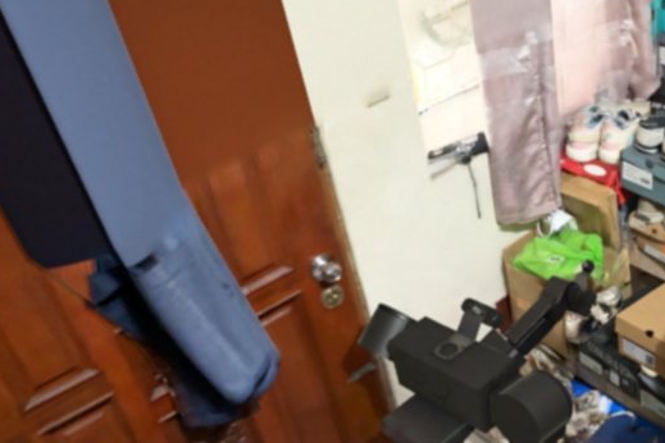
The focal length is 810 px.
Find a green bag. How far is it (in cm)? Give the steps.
Location: (558, 259)
Edges: (520, 252), (603, 256)
Size in pixels = √((603 - 520)² + (256 - 252)²) = 83 px
Real size ≈ 23.6 cm
Depth = focal length · real size / size in pixels = 810 · 23.6 / 83 = 230.3 cm
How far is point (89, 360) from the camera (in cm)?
172.9
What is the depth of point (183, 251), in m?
1.62
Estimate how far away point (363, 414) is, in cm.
231.3
